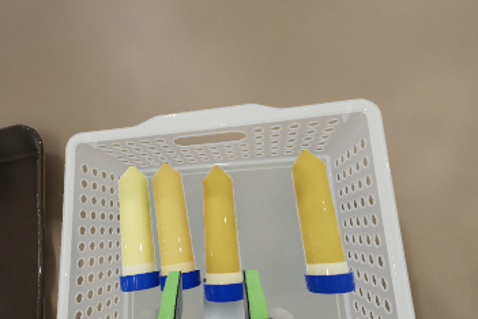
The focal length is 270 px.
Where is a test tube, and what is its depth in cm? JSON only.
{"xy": [215, 198], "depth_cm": 22.0}
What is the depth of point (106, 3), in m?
0.325
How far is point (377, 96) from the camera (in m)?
0.237
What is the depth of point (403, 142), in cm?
22.6
